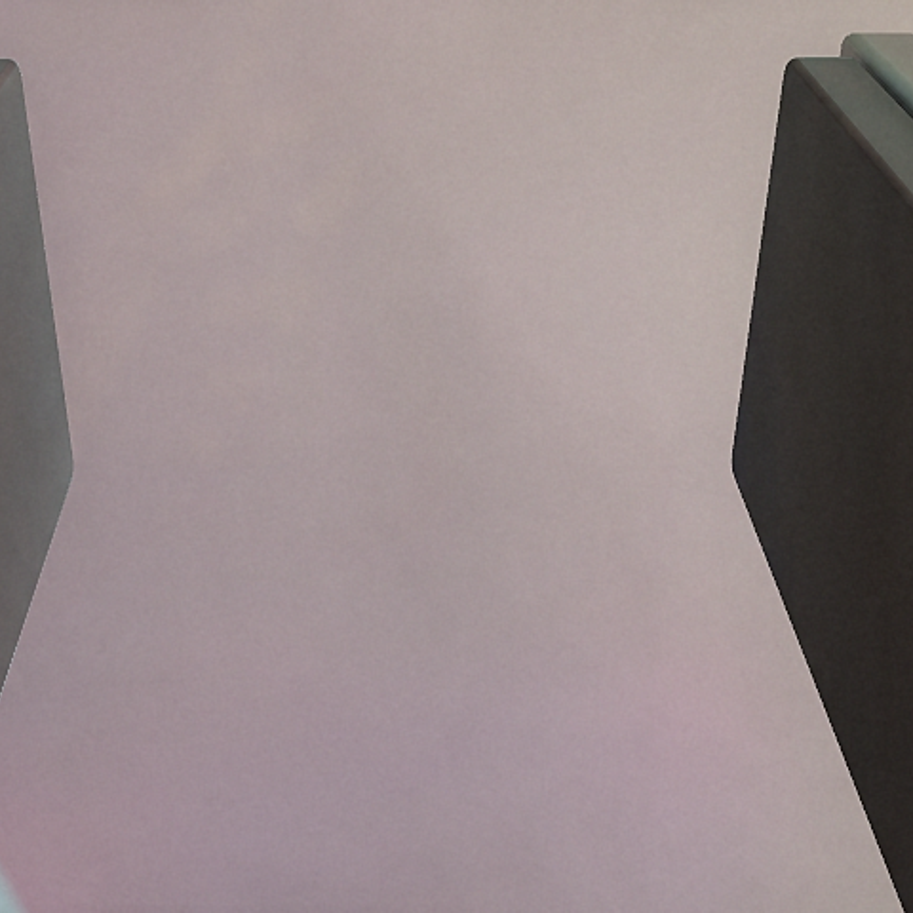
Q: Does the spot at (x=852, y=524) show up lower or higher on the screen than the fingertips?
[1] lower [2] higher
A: [1]
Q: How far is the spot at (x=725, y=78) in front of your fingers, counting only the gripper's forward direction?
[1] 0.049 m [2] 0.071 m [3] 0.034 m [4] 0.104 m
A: [2]
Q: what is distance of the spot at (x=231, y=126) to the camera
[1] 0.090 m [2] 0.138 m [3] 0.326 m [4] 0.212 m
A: [2]
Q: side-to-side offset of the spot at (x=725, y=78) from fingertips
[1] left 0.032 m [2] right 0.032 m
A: [2]
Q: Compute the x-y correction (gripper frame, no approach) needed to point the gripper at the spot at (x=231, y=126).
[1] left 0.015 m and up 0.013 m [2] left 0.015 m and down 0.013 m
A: [2]
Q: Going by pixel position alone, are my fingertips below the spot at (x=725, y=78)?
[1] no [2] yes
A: [2]
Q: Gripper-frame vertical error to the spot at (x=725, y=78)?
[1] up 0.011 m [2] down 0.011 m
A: [2]
